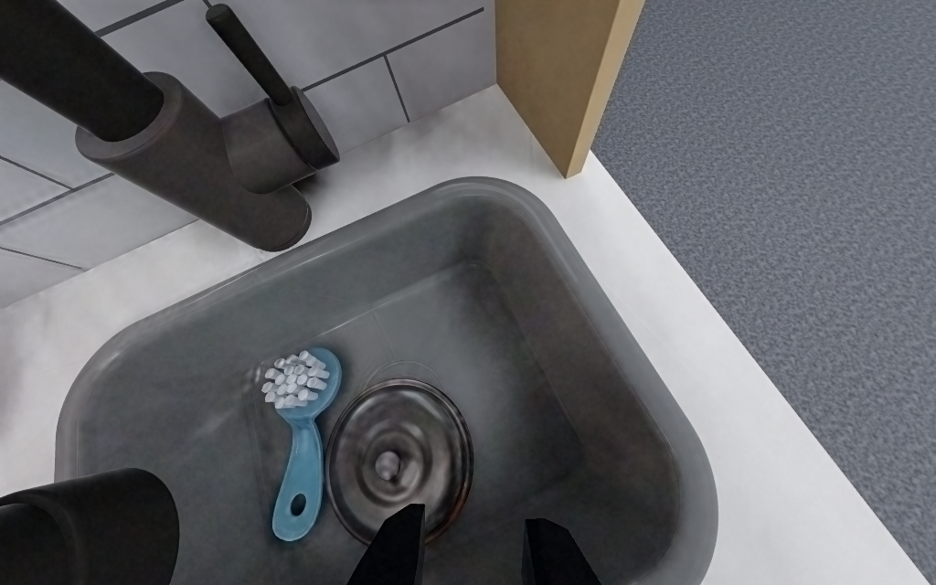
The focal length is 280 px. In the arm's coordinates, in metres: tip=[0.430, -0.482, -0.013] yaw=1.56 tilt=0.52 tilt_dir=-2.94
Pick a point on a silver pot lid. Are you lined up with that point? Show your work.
Silver pot lid: at (411, 455)
Going straight down, the gripper lands at: (486, 465)
Error right in the picture ~ -0.041 m
Error up in the picture ~ 0.006 m
Picture right, in the arm's axes = (cos(yaw), sin(yaw)) = (cos(1.56), sin(1.56)) = (0.011, 1.000)
Picture up, in the arm's axes = (-sin(yaw), cos(yaw)) = (-1.000, 0.011)
Move = error right * picture right + error up * picture up = -0.041 * (0.011, 1.000) + 0.006 * (-1.000, 0.011) = (-0.006, -0.041) m
Target = tip + move = (0.430, -0.482) + (-0.006, -0.041) = (0.424, -0.523) m
Length of the move = sqrt((-0.006)**2 + (-0.041)**2) = 0.041 m
Lined up (within 0.02 m)? 0.041 >= 0.02, so no
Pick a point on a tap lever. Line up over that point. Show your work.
Tap lever: at (298, 124)
Going straight down, the gripper lands at: (486, 465)
Error right in the picture ~ -0.059 m
Error up in the picture ~ 0.135 m
Picture right, in the arm's axes = (cos(yaw), sin(yaw)) = (cos(1.56), sin(1.56)) = (0.011, 1.000)
Picture up, in the arm's axes = (-sin(yaw), cos(yaw)) = (-1.000, 0.011)
Move = error right * picture right + error up * picture up = -0.059 * (0.011, 1.000) + 0.135 * (-1.000, 0.011) = (-0.136, -0.058) m
Target = tip + move = (0.430, -0.482) + (-0.136, -0.058) = (0.294, -0.540) m
Length of the move = sqrt((-0.136)**2 + (-0.058)**2) = 0.148 m
Lined up before the move (within 0.02 m)? 0.148 >= 0.02, so no
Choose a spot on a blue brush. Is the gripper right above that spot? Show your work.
Blue brush: at (290, 390)
Going straight down, the gripper lands at: (486, 465)
Error right in the picture ~ -0.108 m
Error up in the picture ~ 0.041 m
Picture right, in the arm's axes = (cos(yaw), sin(yaw)) = (cos(1.56), sin(1.56)) = (0.011, 1.000)
Picture up, in the arm's axes = (-sin(yaw), cos(yaw)) = (-1.000, 0.011)
Move = error right * picture right + error up * picture up = -0.108 * (0.011, 1.000) + 0.041 * (-1.000, 0.011) = (-0.042, -0.108) m
Target = tip + move = (0.430, -0.482) + (-0.042, -0.108) = (0.388, -0.590) m
Length of the move = sqrt((-0.042)**2 + (-0.108)**2) = 0.116 m
Lined up (within 0.02 m)? 0.116 >= 0.02, so no
